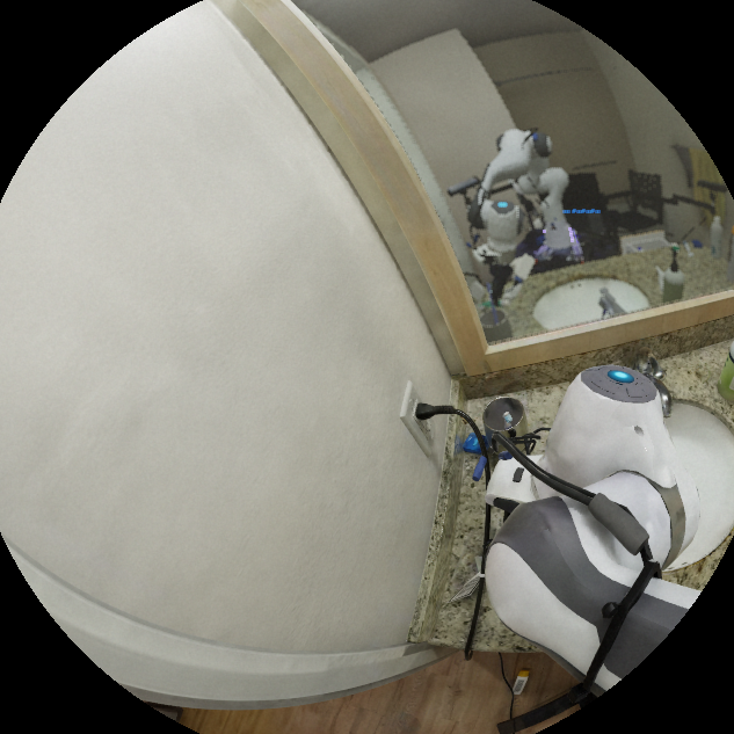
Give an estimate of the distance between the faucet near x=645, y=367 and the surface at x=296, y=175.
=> 26.8 inches
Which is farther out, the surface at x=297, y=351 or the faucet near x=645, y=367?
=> the faucet near x=645, y=367
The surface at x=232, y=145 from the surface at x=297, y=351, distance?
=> 8.8 inches
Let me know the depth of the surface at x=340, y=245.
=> 12.9 inches
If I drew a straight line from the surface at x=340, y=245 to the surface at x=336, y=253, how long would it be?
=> 0.8 inches
